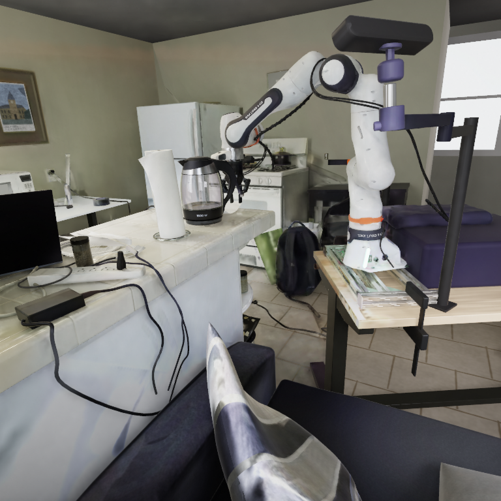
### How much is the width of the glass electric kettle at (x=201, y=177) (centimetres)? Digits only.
21.3

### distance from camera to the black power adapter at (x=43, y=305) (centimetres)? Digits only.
68.6

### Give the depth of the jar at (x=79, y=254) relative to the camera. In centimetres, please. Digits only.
89.1

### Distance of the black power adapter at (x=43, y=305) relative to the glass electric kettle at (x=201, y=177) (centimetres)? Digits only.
71.9

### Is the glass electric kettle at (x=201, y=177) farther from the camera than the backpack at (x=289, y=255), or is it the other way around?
backpack

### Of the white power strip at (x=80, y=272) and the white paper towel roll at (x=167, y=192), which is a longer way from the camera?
white paper towel roll

